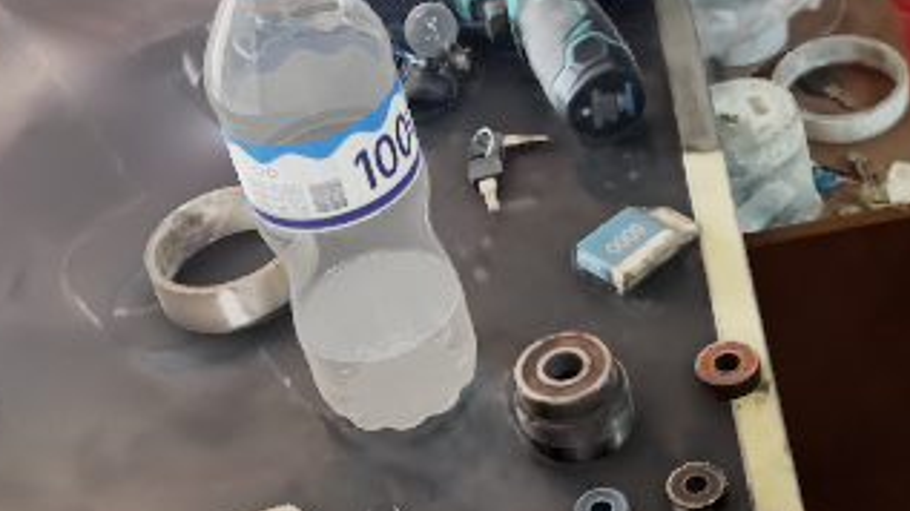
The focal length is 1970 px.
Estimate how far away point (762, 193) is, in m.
1.169
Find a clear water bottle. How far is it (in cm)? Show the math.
Pixel: (291, 124)
Edges: (252, 220), (427, 169)
Size in the image = √((427 − 252)² + (220 − 169)²) = 182 px
Actual size ≈ 8.1 cm
Distance = focal length × actual size / size in the image = 1970 × 8.1 / 182 = 87.7 cm
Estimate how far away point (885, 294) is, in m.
1.172
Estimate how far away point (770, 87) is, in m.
1.203
